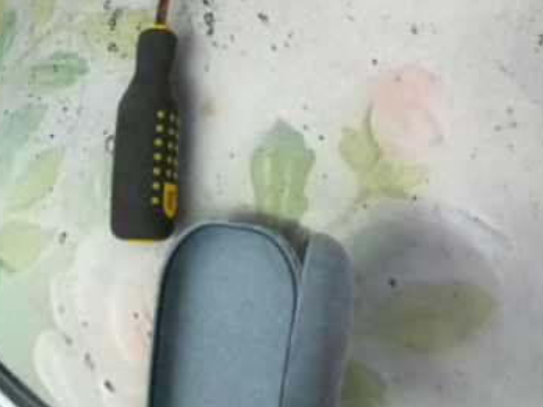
(1) Can you estimate how far the blue glasses case at <258, 356> is from the black screwdriver at <144, 118> in millimetres?
Solution: 108mm
(2) What's the distance from my viewpoint to the black screwdriver at <144, 118> in millimetres?
Solution: 178mm
(3) How far is the point at <105, 345> to the point at <476, 5> in millimetres?
Solution: 235mm
